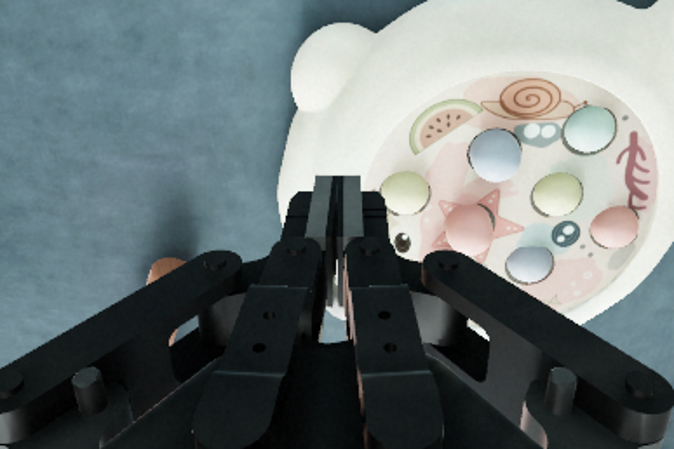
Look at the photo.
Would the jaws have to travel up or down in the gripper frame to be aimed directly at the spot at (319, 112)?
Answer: In the gripper's frame, pointing straight at the spot at (319, 112) requires the gripper to move down.
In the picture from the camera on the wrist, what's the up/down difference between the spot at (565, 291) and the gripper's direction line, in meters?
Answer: For the arm to point straight at the spot at (565, 291), its up/down shift in the gripper's own frame is 0.106 m down.
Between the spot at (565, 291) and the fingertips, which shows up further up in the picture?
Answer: In the picture, the fingertips appear further up.
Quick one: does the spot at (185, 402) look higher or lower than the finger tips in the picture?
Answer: The spot at (185, 402) is lower in the picture.
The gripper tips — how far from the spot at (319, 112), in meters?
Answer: The spot at (319, 112) lies roughly 0.125 m from the fingertips.
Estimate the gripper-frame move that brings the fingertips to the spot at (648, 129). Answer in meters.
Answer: The hand-frame displacement from the fingertips to the spot at (648, 129) is 0.134 m right, 0.014 m down and 0.096 m forward.
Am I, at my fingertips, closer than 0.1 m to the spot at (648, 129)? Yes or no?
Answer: No.
